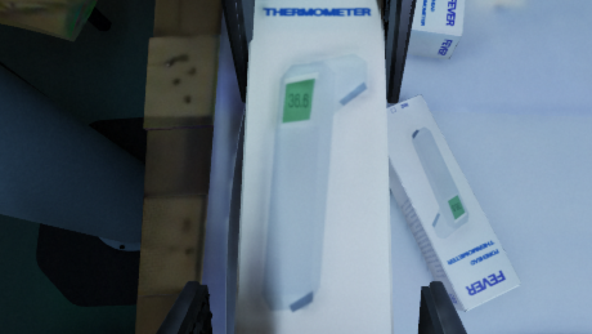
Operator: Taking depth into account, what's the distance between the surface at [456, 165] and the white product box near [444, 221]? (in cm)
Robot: Roughly 4.2 cm in a straight line.
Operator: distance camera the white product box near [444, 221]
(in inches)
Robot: 12.6 in or so.
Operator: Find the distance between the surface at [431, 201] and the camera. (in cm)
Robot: 32.3 cm from the camera.
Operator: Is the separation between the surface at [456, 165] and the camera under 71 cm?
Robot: yes
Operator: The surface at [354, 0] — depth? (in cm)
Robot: 15.4 cm from the camera.
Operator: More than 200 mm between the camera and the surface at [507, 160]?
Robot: yes
